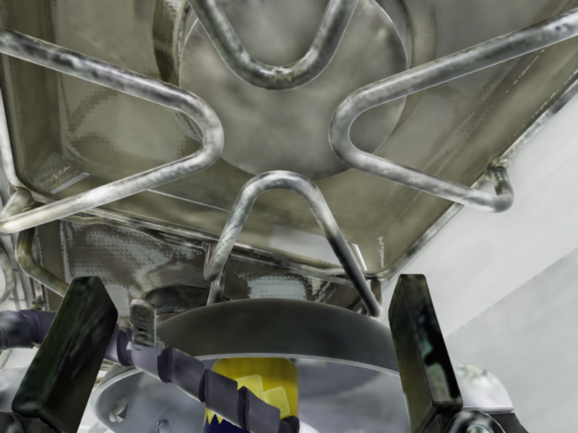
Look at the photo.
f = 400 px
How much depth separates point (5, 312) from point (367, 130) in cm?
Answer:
4.2 cm
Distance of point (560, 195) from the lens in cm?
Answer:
19.3 cm
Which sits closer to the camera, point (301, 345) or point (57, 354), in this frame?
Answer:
Point (57, 354)
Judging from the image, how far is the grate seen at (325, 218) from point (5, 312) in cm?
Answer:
11.4 cm
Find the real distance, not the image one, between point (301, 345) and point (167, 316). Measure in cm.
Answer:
15.4 cm
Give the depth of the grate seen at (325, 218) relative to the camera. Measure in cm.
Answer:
16.8 cm
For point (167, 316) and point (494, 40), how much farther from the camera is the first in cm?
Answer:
17.3 cm
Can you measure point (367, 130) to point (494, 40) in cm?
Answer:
5.8 cm
